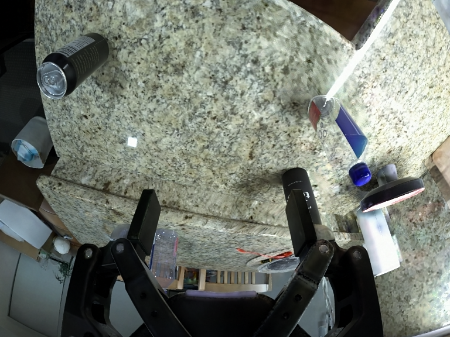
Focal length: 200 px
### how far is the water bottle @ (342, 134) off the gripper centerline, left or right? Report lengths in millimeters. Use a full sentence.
The sideways correction needed to align the end effector with the water bottle @ (342, 134) is 168 mm right.

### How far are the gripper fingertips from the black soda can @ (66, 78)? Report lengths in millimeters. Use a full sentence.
From the fingertips, the distance to the black soda can @ (66, 78) comes to 227 mm.

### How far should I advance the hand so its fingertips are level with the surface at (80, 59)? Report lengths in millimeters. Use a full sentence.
The axial distance from the jaws to the surface at (80, 59) is 134 mm.

